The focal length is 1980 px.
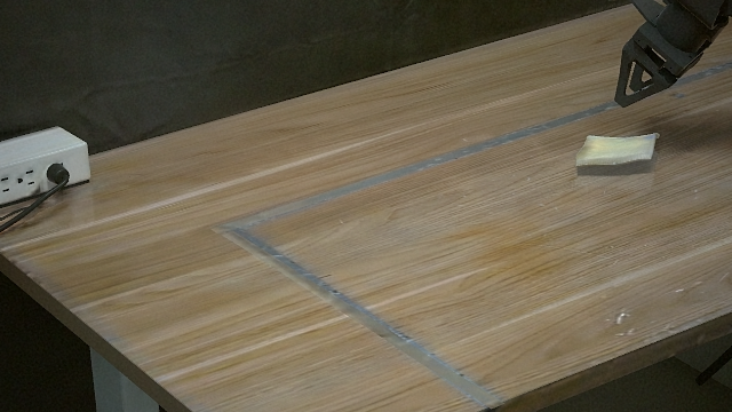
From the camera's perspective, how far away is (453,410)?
173.1cm

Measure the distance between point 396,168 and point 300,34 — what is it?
263 millimetres

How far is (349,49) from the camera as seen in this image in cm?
243.9

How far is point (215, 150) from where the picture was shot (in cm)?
228.2

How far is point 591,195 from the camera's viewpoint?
2130 mm

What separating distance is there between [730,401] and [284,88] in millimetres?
1342

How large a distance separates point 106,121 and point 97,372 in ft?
1.327

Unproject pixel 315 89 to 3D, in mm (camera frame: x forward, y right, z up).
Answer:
(2440, -63, 143)

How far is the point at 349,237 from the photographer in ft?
6.749

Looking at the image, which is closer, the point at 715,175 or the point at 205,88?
the point at 715,175

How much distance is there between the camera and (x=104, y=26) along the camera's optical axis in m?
2.229

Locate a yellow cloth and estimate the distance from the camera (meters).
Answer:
(637, 151), 2.176 meters

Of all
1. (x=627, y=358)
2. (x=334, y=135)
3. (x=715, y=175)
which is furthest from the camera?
(x=334, y=135)

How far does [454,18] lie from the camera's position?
2.527 metres

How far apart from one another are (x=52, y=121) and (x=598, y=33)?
0.752m

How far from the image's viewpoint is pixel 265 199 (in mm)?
2152

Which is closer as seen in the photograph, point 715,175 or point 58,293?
point 58,293

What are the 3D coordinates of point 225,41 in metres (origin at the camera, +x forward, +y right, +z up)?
(2.326, -0.164, 0.192)

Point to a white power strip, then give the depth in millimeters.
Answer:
(62, 164), 2181 millimeters
